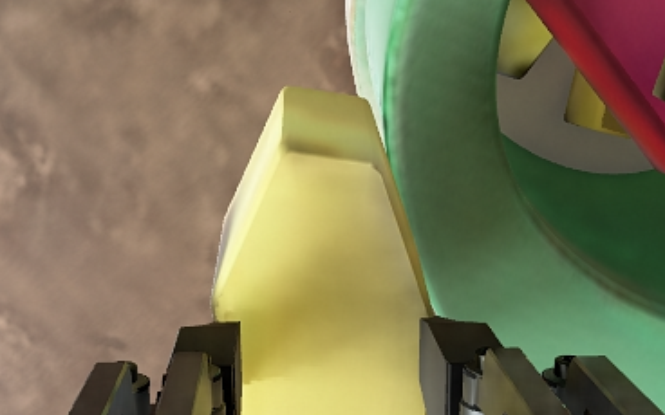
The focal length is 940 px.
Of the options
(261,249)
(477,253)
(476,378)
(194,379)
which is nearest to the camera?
(194,379)

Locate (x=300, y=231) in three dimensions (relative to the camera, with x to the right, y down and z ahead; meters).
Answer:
(-0.007, 0.005, 0.204)

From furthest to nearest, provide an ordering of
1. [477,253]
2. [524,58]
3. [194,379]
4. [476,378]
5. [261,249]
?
[524,58] → [477,253] → [261,249] → [476,378] → [194,379]

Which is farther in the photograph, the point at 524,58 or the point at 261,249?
the point at 524,58

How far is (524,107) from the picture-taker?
1.347 feet

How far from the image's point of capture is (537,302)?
0.288 meters

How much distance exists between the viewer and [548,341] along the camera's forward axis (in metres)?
0.292

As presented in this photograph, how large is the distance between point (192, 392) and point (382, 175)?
7.9cm

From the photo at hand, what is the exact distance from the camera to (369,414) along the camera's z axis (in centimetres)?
21.9

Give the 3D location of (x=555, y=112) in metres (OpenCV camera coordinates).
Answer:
(0.094, -0.040, 0.412)

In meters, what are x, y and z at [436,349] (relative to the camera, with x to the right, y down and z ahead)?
(0.020, 0.028, 0.188)

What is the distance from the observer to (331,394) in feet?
0.711

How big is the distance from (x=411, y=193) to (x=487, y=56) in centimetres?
4.4

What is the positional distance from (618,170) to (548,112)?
41 millimetres

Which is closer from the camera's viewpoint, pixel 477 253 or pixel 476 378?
pixel 476 378

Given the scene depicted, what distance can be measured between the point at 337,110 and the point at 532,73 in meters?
0.200

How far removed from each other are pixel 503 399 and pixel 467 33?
0.142 meters

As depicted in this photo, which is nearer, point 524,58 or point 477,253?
point 477,253

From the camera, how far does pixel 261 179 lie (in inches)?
8.10

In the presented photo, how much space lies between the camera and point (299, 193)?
201 millimetres

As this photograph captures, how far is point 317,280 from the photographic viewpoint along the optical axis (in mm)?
208

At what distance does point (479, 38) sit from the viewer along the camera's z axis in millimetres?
266

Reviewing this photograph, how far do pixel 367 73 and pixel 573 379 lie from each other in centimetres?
26.2
